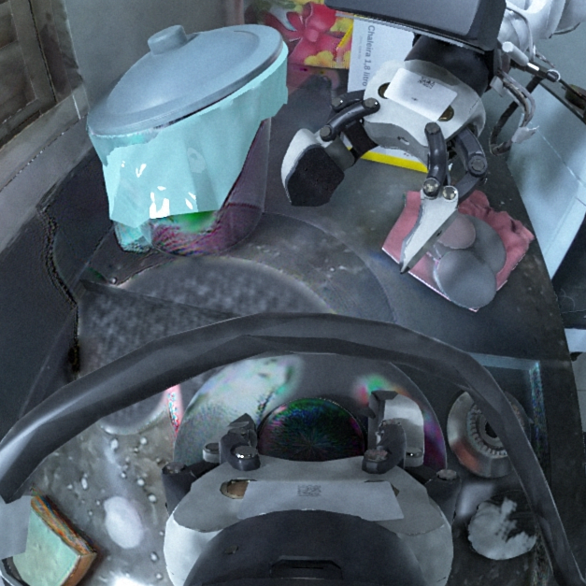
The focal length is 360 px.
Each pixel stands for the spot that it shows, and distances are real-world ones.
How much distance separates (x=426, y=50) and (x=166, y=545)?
0.849 ft

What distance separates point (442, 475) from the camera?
10.8 cm

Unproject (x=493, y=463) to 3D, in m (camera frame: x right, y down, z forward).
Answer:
(0.161, 0.142, 0.236)

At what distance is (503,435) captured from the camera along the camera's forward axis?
6.2 centimetres

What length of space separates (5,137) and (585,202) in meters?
1.06

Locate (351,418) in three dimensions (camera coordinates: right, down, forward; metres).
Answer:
(0.031, 0.067, 0.179)

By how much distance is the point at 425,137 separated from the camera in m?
0.18

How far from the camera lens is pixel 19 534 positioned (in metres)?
0.03

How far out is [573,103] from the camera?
642 millimetres

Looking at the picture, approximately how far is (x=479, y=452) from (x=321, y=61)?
2.023 feet

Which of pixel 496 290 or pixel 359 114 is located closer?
pixel 359 114

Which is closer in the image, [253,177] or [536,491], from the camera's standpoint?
[536,491]

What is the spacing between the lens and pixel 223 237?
0.34 m

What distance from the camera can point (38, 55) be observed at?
0.23 metres

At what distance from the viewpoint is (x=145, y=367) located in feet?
0.13

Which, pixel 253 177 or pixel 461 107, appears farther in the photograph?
pixel 253 177

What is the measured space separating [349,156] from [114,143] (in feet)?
0.57
